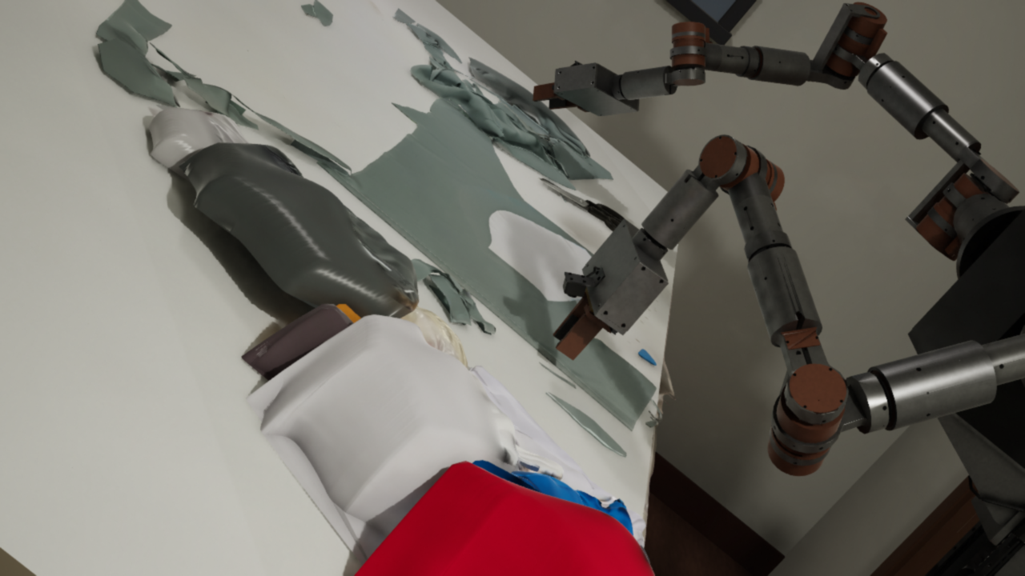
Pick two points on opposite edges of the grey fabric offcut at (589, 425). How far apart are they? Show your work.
True span ≈ 11.1 cm
Edges: (553, 394), (626, 456)
Span in pixels = √((626 - 553)² + (456 - 394)²) = 96 px
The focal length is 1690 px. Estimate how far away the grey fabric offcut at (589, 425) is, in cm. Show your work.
Depth = focal length × true span / span in pixels = 1690 × 11.1 / 96 = 195.4 cm
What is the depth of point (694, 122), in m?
4.474
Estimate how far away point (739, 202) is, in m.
1.936
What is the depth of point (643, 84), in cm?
283.3
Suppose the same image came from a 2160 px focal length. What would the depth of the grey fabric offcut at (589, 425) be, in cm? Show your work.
Depth = focal length × true span / span in pixels = 2160 × 11.1 / 96 = 249.8 cm
